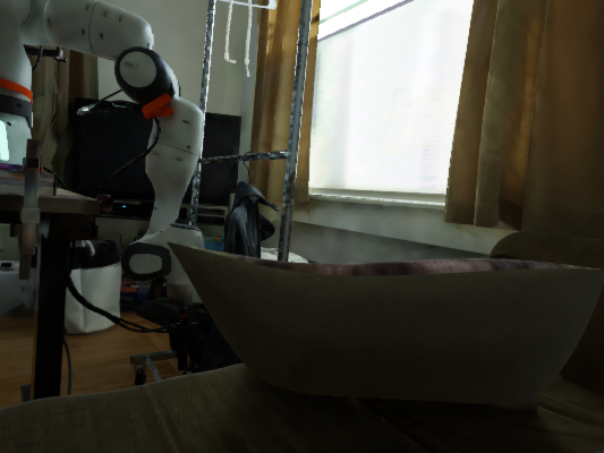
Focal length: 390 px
The real-world distance between the dark garment seen at (243,216) and the pillow seen at (285,326) is approximately 61.9 cm.
The depth gap between the surface at (95,207) and the farther dark garment seen at (243,216) is 25.4 cm.
Along the camera's viewing axis, the clothes rack seen at (292,163) is 86.5 cm out.
Of the surface at (517,179) and the pillow seen at (285,326), the lower depth value goes to the pillow seen at (285,326).
Measured from the camera, the surface at (332,334) is 33.5 cm away.
